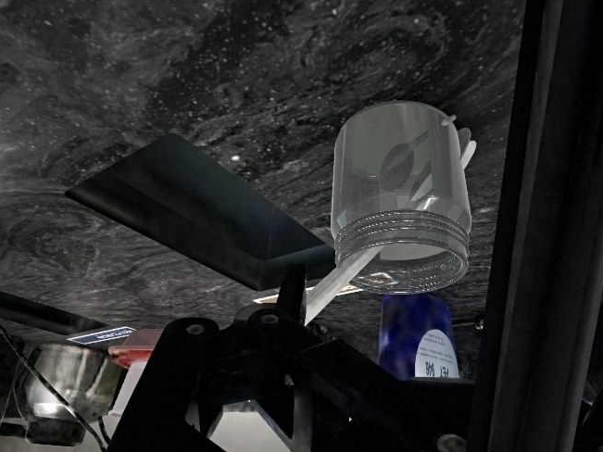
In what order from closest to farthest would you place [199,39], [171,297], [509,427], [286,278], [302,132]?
1. [509,427]
2. [286,278]
3. [199,39]
4. [302,132]
5. [171,297]

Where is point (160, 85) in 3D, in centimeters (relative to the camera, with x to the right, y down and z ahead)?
(-7.8, -7.8, 24.3)

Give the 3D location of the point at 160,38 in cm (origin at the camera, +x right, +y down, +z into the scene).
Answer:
(-6.9, -9.2, 21.7)

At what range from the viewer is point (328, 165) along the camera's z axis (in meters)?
0.293

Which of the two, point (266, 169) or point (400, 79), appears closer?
point (400, 79)

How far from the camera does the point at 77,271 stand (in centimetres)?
49.2

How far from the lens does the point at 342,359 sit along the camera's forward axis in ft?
0.303

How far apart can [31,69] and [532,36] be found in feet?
0.903

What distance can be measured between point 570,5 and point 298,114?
0.236 m

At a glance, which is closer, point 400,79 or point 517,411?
point 517,411

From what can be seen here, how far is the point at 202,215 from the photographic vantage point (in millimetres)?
626

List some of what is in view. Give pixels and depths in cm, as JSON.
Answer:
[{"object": "clear jar", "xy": [406, 189], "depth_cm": 20.1}]

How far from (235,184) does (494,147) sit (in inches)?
19.14

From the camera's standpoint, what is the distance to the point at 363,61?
219mm

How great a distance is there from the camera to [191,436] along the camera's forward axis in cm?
7.6

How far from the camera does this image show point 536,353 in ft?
0.107

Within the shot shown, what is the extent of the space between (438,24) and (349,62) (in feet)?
0.148

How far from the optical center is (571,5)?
0.080ft
